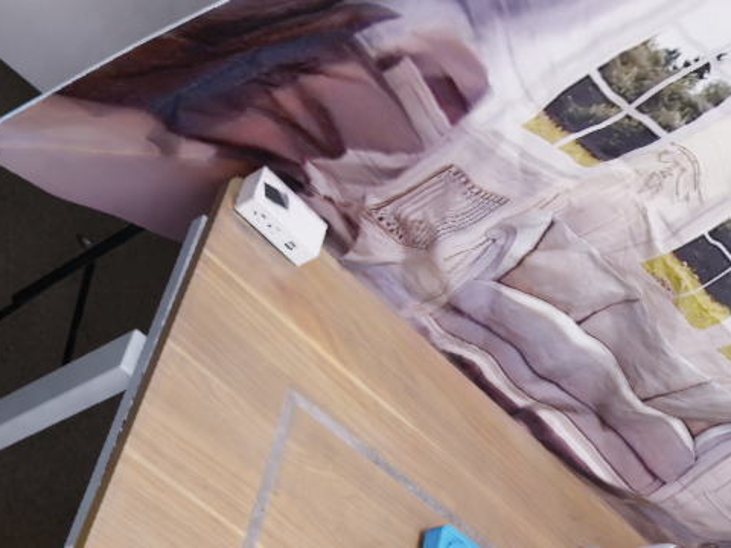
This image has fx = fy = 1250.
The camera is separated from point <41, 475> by 8.1 ft.
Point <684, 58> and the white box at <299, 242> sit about 2.0 ft from each other.
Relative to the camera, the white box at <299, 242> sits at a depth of 6.1 ft.
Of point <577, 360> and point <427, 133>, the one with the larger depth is point <577, 360>.
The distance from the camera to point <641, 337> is 6.5 ft.
